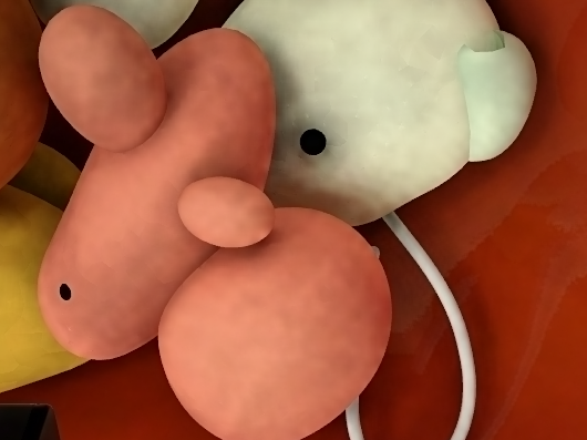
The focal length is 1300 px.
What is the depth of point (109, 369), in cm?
22.5
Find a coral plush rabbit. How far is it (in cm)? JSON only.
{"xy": [151, 182], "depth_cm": 16.8}
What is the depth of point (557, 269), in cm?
20.3
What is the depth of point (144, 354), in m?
0.225
